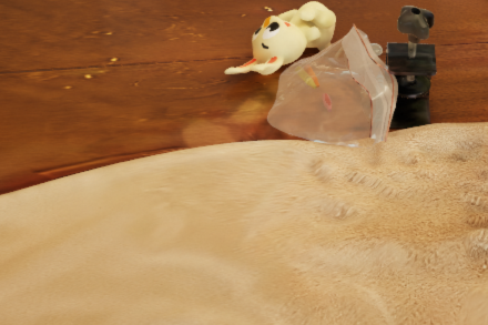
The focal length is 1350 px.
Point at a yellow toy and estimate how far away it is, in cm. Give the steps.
Pixel: (286, 33)
Edges: (268, 17), (288, 63)
Size in pixels = √((288 − 268)² + (63 − 17)²) = 50 px
True size ≈ 5.4 cm
Depth = focal length × true size / size in pixels = 1350 × 5.4 / 50 = 145.8 cm
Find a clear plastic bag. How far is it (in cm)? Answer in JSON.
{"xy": [334, 101], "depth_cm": 134.5}
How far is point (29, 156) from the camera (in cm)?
134.4
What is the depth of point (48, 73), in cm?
145.5
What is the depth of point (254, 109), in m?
1.397
